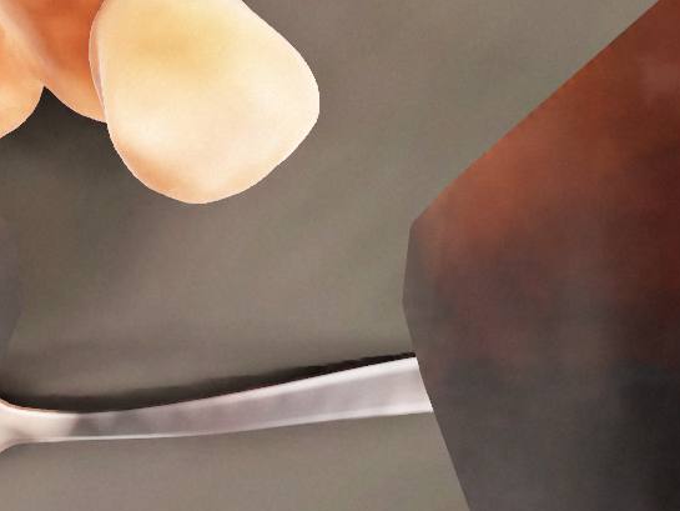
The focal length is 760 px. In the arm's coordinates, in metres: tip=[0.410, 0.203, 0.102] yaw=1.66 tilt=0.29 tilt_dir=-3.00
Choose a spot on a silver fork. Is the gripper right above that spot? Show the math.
Silver fork: at (340, 385)
Spot straight below the gripper: (237, 165)
Gap right in the picture ~ 0.022 m
Gap up in the picture ~ -0.046 m
Picture right, in the arm's axes = (cos(yaw), sin(yaw)) = (cos(1.66), sin(1.66)) = (-0.089, 0.996)
Picture up, in the arm's axes = (-sin(yaw), cos(yaw)) = (-0.996, -0.089)
Move = gap right * picture right + gap up * picture up = 0.022 * (-0.089, 0.996) + (-0.046) * (-0.996, -0.089) = (0.044, 0.026) m
New position = tip + move = (0.410, 0.203) + (0.044, 0.026) = (0.454, 0.229) m
Length of the move = sqrt(0.044**2 + 0.026**2) = 0.051 m
Lined up (within 0.02 m)? 0.051 >= 0.02, so no
